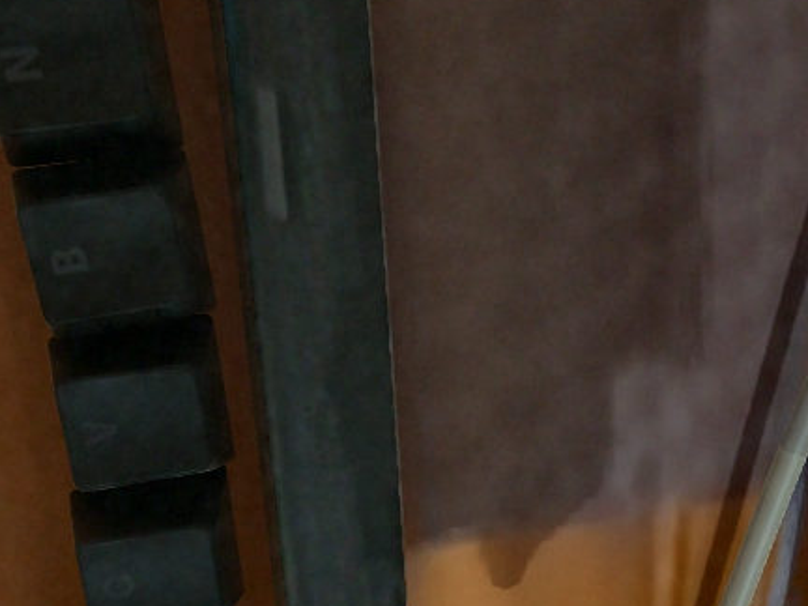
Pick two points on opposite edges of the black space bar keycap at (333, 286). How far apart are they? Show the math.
True size ≈ 1.7 cm
Endpoints: (241, 297), (388, 281)
Size in pixels = sqrt((388 - 241)^2 + (297 - 281)^2) = 148 px
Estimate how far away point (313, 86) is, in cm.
9.3
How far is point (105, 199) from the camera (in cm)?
8.9
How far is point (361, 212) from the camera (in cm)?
9.8
